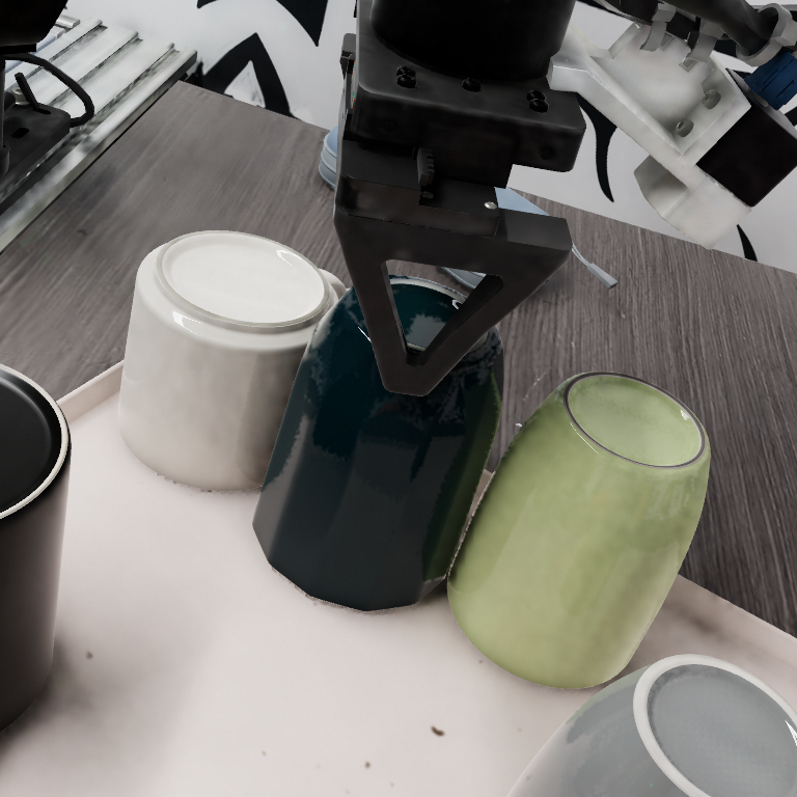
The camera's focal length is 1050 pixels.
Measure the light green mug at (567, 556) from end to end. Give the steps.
Real size ≈ 12.3 cm
Edge pixels: (510, 673), (654, 384)
Apparent size = √((654 - 510)² + (673 - 384)²) = 323 px
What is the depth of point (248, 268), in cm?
44.4
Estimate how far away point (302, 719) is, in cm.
36.7
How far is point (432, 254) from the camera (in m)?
0.30
